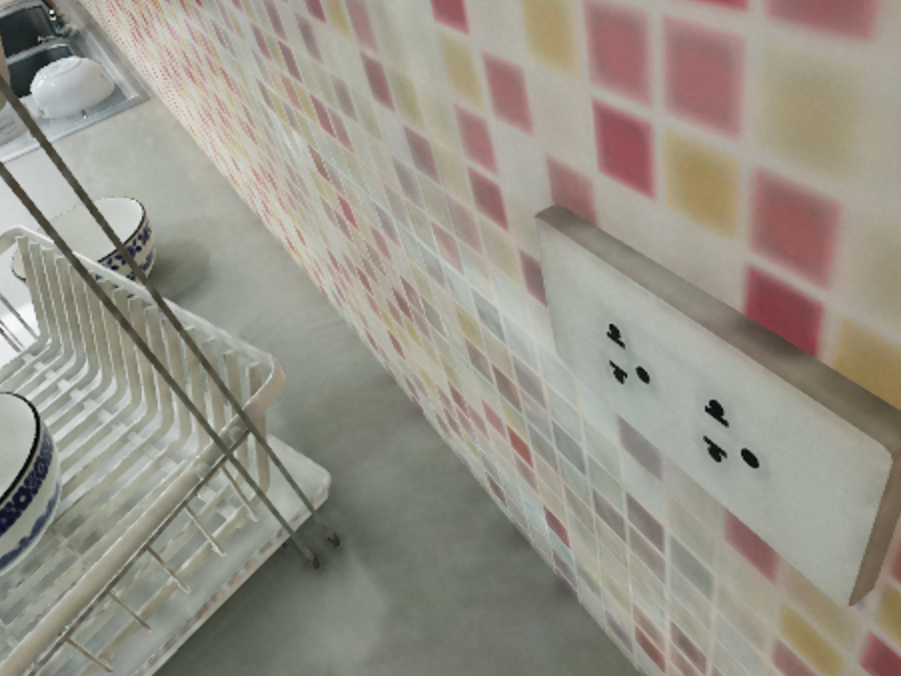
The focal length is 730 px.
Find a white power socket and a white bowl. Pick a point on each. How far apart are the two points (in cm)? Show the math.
White power socket: pixel (692, 357), depth ≈ 18.5 cm
White bowl: pixel (66, 97), depth ≈ 130.0 cm
Difference in the image plane ≈ 84.9 cm
Depth difference = 130.0 − 18.5 = 111.5 cm
Distance = √(difference in the image plane² + depth difference²) = √(84.9² + 111.5²) = 140.1 cm
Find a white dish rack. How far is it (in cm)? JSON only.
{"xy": [72, 319], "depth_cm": 63.7}
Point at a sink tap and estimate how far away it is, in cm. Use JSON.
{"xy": [62, 27], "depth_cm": 167.2}
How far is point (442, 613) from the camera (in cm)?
47.5
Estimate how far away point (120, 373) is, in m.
0.608
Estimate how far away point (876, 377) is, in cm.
14.8
